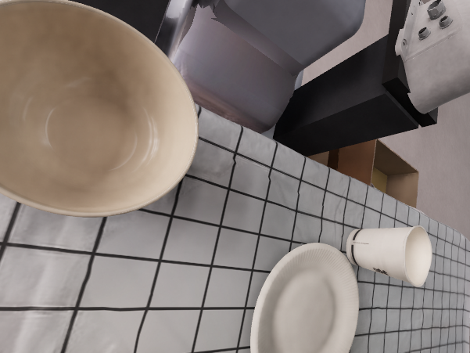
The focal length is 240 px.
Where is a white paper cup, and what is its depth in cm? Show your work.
Location: (371, 252)
Edge pixels: (381, 273), (398, 227)
Apparent span = sqrt((398 - 381)^2 + (273 - 227)^2) = 49 px
Real span: about 6.2 cm
Distance from the camera = focal length * real span / apparent span = 240 * 6.2 / 49 = 30.4 cm
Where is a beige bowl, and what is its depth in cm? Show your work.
Location: (1, 105)
Edge pixels: (15, 200), (108, 14)
Apparent span = sqrt((108 - 15)^2 + (200 - 14)^2) = 208 px
Real span: about 11.3 cm
Distance from the camera = focal length * real span / apparent span = 240 * 11.3 / 208 = 13.0 cm
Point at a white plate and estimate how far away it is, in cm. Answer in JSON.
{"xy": [300, 297], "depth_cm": 27.9}
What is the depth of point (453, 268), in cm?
57.6
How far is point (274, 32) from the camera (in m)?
0.40
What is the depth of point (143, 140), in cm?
18.6
